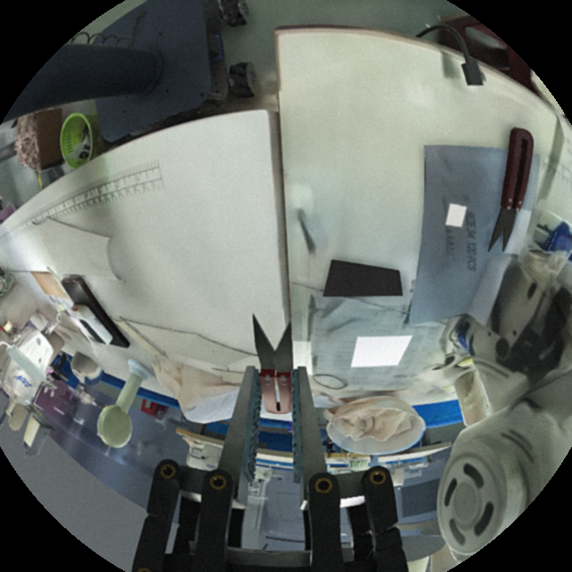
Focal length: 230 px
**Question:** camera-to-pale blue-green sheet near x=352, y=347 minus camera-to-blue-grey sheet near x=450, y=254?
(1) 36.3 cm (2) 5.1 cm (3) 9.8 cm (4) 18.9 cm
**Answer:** 3

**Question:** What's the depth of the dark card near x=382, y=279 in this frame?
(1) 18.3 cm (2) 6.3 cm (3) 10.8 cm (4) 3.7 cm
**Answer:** 1

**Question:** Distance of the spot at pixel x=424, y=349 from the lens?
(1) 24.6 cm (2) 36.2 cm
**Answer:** 1

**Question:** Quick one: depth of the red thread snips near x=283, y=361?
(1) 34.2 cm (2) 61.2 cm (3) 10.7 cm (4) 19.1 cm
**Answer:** 3

